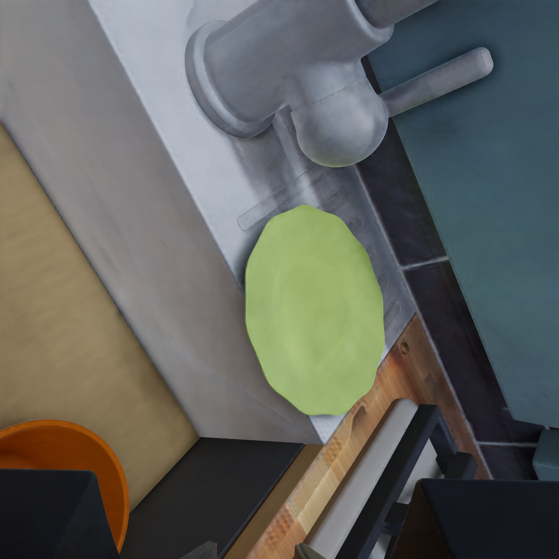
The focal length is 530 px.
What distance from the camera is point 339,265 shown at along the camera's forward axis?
262 millimetres

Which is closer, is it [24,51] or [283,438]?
[24,51]

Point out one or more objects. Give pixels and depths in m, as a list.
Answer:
- yellow green plate [309,347]: 0.241 m

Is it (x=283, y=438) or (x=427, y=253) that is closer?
(x=283, y=438)

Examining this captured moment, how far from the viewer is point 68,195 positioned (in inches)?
10.18

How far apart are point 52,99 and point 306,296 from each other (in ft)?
0.46

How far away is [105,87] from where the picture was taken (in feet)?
0.68

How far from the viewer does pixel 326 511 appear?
0.766 feet

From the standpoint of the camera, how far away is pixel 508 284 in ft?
0.80

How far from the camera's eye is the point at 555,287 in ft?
0.75

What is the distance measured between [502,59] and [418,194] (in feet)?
0.31

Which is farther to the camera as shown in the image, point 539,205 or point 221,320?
point 221,320

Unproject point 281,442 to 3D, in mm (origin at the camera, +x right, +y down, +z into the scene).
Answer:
(1, 80, 261)

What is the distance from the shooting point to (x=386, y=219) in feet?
0.99

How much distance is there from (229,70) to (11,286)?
13.9cm

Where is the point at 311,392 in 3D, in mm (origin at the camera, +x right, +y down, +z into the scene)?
(14, 49, 233)

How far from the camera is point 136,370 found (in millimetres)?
285

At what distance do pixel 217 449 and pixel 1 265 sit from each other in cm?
14.1
